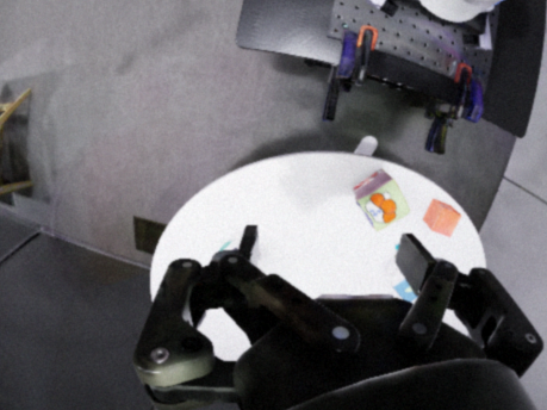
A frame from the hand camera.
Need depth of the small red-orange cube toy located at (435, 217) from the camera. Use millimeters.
491
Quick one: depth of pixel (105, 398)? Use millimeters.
803
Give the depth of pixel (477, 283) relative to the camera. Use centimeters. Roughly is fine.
10
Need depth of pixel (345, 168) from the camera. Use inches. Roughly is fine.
20
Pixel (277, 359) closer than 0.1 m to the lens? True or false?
true
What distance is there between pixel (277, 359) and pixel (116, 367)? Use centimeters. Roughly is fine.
134
